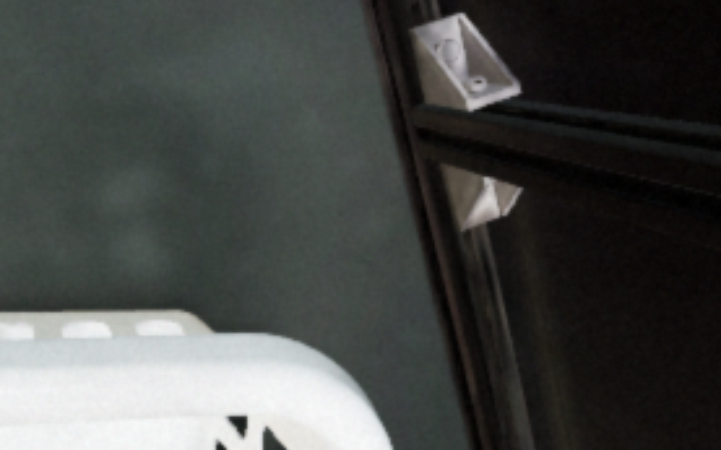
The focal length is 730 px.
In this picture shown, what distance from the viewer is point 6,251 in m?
0.245

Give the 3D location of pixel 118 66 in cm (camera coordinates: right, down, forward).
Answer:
(-8.7, -5.7, 24.7)

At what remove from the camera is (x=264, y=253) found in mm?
288

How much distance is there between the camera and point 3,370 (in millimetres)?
148

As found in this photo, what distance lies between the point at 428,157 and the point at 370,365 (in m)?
0.095

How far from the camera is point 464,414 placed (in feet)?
1.125

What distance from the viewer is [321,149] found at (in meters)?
0.288

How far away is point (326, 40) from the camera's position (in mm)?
278

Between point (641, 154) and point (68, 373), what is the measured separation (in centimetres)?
13.8

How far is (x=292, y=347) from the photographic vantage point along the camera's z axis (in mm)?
184

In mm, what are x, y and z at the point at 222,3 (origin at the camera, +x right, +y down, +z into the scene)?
(-51, -81, 257)

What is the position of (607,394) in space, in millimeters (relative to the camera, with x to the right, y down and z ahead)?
(80, 57, 285)

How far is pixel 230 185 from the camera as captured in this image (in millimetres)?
276

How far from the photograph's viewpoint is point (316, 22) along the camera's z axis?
10.79 inches

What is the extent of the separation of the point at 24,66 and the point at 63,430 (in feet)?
0.453
